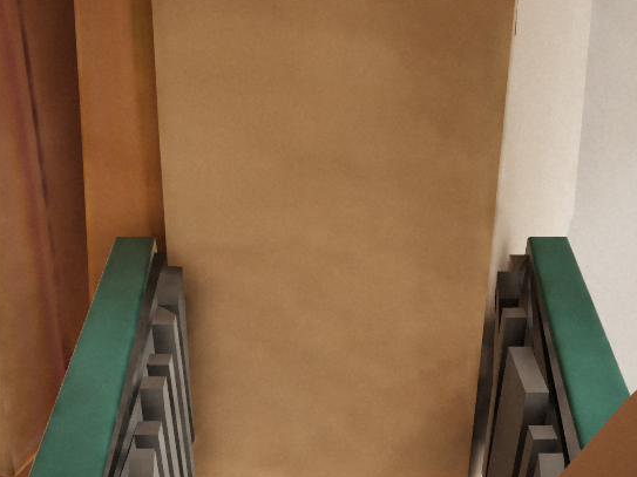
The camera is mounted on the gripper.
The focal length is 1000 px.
<question>What is the distance between the camera and the spot at (249, 219) (centimeters)? Digits only.</question>
<answer>9.6</answer>
<question>In this picture, how far from the camera is the spot at (154, 124) (centimeters)? Digits only.</question>
<answer>10.9</answer>
<question>How much distance lies between the spot at (173, 329) and the spot at (189, 348), point to point (centimeters)? Digits only.</question>
<answer>1.1</answer>
<question>Along the viewing direction, how far away is the spot at (513, 297) (centimeters)? Digits only.</question>
<answer>9.7</answer>
